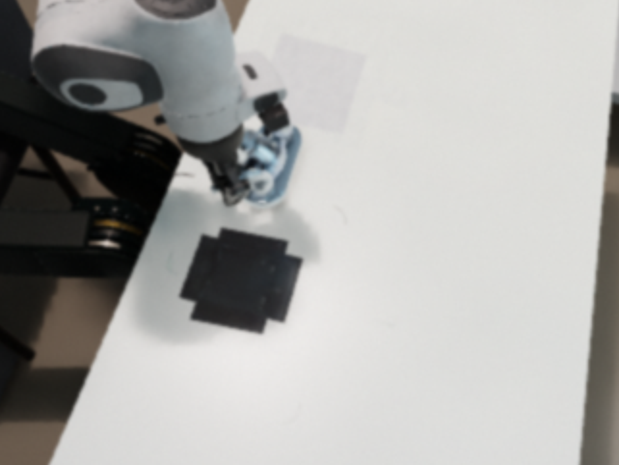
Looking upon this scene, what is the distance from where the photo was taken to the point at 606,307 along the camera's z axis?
168.0 centimetres

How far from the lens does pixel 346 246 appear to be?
3.198 feet

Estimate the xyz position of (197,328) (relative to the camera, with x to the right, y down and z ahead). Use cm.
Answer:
(-13.2, 12.2, 92.9)

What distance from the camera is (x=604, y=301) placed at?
1.687m

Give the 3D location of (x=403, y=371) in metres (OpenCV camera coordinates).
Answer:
(0.125, 0.177, 0.890)

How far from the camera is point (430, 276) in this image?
94.8cm

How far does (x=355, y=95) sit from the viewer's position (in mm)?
1091

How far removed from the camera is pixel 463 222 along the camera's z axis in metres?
0.985

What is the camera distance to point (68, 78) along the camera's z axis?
67.7cm

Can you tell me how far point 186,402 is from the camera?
0.887 m

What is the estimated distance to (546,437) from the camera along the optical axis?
2.761 feet

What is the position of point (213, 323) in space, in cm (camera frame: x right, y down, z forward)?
(-11.4, 11.5, 93.1)
